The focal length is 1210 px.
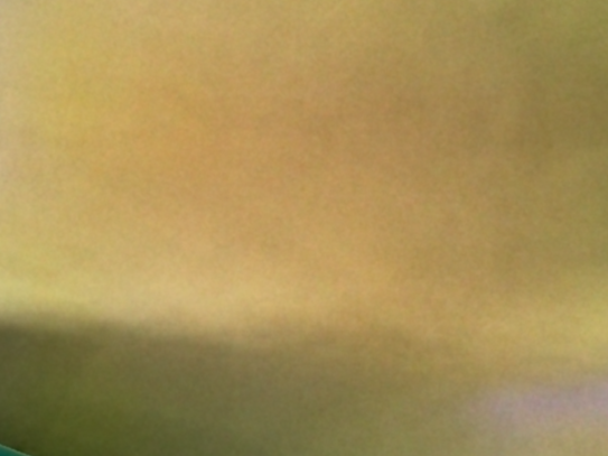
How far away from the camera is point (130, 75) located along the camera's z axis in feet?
0.63

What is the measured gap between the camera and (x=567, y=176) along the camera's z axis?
0.660ft

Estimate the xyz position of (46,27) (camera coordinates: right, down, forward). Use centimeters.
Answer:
(-4.0, -3.1, 18.8)

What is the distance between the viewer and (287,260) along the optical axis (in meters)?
0.21

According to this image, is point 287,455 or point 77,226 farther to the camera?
point 287,455

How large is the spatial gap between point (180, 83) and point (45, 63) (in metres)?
0.02

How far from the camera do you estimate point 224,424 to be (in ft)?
0.74

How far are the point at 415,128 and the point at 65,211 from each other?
2.38 inches

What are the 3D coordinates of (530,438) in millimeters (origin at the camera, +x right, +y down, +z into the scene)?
(42, 39, 228)

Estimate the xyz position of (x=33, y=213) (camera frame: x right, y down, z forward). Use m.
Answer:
(-0.046, -0.002, 0.204)

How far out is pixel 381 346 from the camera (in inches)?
8.56

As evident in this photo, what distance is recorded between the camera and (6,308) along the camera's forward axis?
0.701 feet

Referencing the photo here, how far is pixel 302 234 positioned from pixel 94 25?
0.05 meters

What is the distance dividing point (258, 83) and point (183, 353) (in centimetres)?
5.4

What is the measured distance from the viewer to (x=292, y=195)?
0.20m

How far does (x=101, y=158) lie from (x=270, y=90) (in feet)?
0.10

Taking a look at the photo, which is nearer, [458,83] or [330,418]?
[458,83]

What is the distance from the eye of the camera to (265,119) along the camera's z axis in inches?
7.71

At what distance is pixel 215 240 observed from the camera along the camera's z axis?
0.21m

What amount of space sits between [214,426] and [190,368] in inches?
0.55

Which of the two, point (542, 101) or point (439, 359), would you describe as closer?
point (542, 101)
